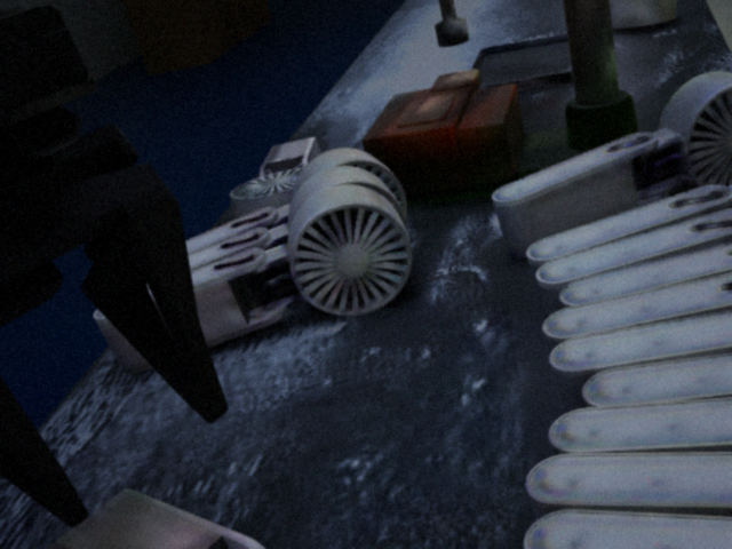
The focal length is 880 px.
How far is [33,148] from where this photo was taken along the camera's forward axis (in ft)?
0.73

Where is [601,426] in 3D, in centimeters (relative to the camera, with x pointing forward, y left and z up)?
(29.7, -7.9, -5.1)

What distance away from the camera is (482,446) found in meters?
0.36

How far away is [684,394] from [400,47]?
0.86 meters

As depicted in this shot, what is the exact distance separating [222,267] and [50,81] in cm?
26.3

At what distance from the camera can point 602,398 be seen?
311mm

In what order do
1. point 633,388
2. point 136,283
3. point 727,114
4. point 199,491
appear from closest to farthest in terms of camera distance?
1. point 633,388
2. point 136,283
3. point 199,491
4. point 727,114

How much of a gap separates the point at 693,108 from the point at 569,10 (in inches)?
4.66

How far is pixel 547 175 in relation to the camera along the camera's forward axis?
0.50 metres

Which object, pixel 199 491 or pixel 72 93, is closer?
pixel 72 93

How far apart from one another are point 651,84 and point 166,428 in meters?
0.51

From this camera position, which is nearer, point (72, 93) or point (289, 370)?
point (72, 93)

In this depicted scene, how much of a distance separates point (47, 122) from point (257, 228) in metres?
0.29

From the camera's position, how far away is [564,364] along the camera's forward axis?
0.34 meters

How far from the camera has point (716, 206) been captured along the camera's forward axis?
405 millimetres

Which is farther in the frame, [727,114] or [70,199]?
[727,114]

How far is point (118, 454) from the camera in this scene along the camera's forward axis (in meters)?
0.42

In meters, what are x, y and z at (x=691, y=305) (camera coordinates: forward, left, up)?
(0.342, -0.126, -0.012)

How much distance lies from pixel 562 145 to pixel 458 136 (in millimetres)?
88

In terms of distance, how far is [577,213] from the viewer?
1.631 feet

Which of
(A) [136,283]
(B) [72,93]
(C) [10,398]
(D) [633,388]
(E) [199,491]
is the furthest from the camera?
(E) [199,491]

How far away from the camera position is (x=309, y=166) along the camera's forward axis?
545mm

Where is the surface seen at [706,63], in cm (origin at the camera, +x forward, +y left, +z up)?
(75.0, -28.9, 17.9)
